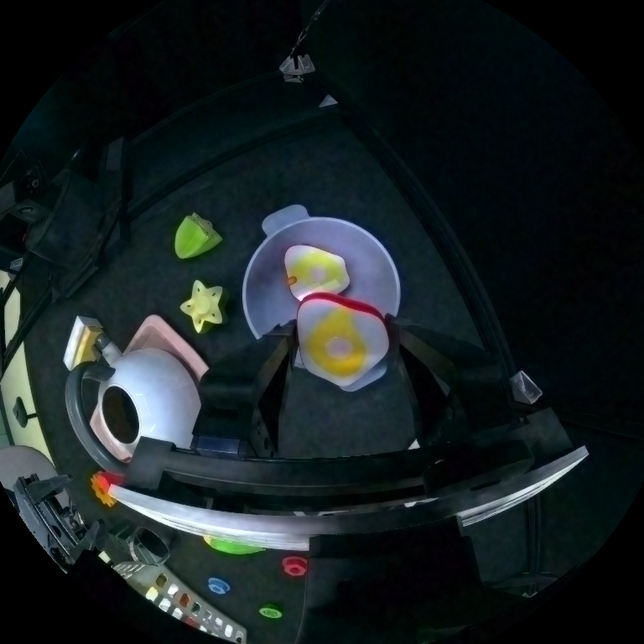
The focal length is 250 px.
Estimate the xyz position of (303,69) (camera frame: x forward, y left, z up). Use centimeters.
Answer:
(25.2, 3.1, 41.4)

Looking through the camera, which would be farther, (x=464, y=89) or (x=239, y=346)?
(x=239, y=346)

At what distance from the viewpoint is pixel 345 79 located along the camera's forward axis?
8.59 inches

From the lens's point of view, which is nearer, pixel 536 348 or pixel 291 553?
pixel 536 348

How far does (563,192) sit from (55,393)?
25.65 inches

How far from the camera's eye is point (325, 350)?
0.138m

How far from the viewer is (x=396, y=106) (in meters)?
0.185

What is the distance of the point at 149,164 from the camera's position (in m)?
0.267

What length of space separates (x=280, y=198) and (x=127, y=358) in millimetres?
229

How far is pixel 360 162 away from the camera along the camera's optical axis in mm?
254

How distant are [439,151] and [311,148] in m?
0.157

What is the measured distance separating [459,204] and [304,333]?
0.200m

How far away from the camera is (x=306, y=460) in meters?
0.063

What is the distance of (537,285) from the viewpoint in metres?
0.148

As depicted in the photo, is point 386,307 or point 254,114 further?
point 254,114

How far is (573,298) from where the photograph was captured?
113mm

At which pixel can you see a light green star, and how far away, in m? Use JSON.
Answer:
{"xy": [205, 300], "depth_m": 0.207}

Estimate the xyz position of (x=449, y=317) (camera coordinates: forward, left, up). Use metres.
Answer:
(0.231, -0.131, 0.005)
